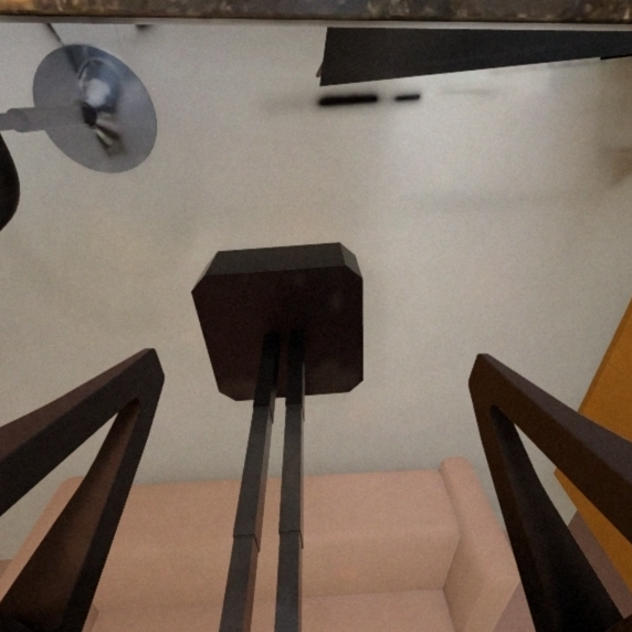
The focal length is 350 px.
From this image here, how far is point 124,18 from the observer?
0.217 meters

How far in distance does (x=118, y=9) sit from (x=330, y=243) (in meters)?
1.143

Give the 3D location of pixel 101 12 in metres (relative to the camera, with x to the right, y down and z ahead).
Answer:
(-0.142, -0.204, 0.212)

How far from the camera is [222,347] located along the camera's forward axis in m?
1.356

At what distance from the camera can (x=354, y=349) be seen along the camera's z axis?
4.532 ft

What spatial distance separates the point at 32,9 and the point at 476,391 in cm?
34.2

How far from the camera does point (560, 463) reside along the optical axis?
0.072 meters

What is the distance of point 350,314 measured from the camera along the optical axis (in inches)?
50.62

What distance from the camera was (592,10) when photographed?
0.215 meters

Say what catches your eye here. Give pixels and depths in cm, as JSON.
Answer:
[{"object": "black bar stool", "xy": [116, 126], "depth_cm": 107.7}]

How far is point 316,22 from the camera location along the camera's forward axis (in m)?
0.225

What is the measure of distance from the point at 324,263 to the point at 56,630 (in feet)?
3.743

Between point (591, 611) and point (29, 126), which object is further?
point (29, 126)

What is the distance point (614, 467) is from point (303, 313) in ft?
4.009

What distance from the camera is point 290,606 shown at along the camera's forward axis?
0.667m

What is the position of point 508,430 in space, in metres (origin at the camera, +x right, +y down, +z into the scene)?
(0.053, 0.030, 0.098)

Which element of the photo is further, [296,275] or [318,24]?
[296,275]

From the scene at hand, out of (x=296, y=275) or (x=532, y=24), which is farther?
(x=296, y=275)
